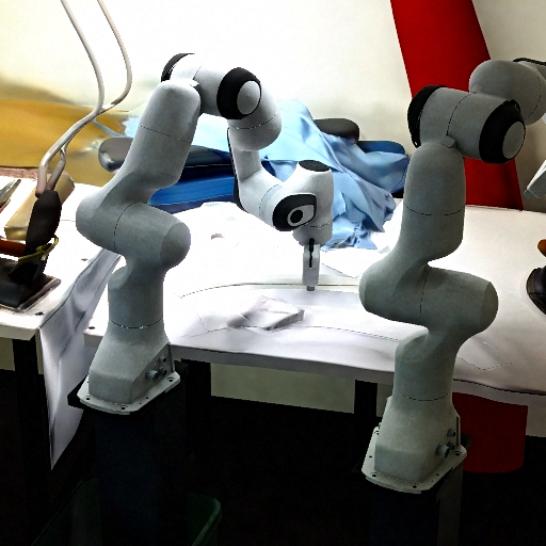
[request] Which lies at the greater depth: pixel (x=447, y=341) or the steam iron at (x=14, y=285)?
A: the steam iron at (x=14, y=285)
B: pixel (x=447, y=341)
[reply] A
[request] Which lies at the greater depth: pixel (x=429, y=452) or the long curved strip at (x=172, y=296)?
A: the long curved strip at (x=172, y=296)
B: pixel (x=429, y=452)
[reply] A
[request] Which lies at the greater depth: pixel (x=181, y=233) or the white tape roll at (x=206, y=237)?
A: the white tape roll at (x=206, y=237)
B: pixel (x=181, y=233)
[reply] A
